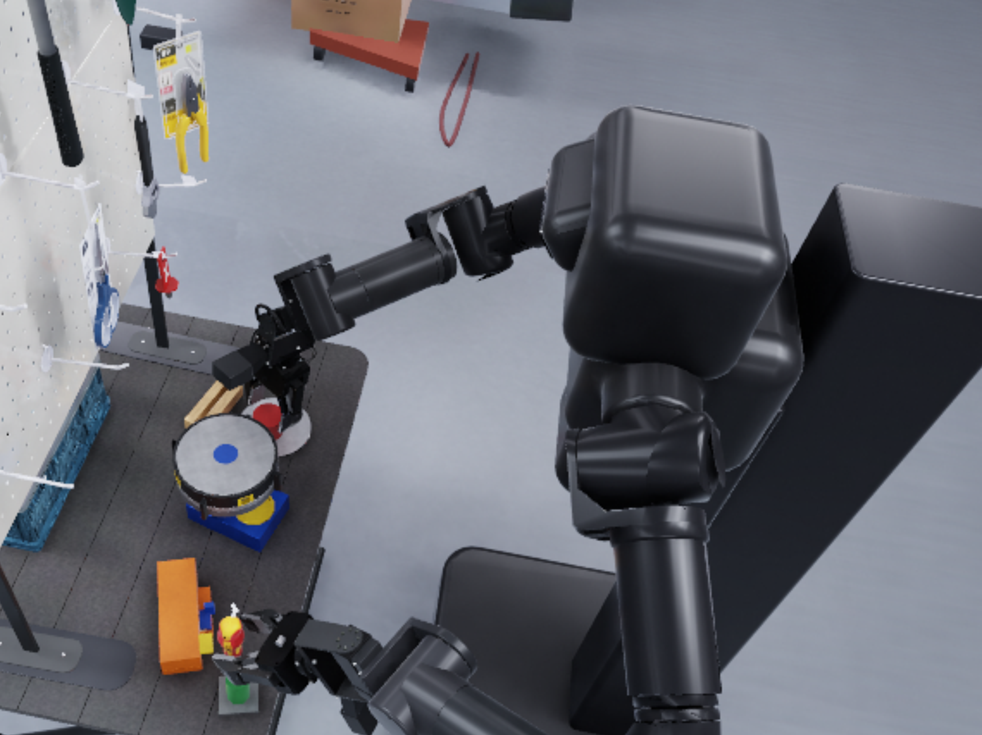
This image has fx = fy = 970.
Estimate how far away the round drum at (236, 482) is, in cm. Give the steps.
Actual size ≈ 14.5 cm
Opposite edges: (181, 495), (279, 473)
Apparent size = sqrt((279 - 181)^2 + (495 - 473)^2) = 100 px
Distance = focal length * actual size / apparent size = 970 * 14.5 / 100 = 140.7 cm
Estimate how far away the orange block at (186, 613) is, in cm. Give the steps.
Actual size ≈ 16.0 cm
Opposite edges: (185, 559), (188, 670)
Apparent size = sqrt((188 - 185)^2 + (670 - 559)^2) = 111 px
Distance = focal length * actual size / apparent size = 970 * 16.0 / 111 = 139.8 cm
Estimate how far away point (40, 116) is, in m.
1.05
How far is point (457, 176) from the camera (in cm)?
320.9
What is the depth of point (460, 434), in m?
2.53
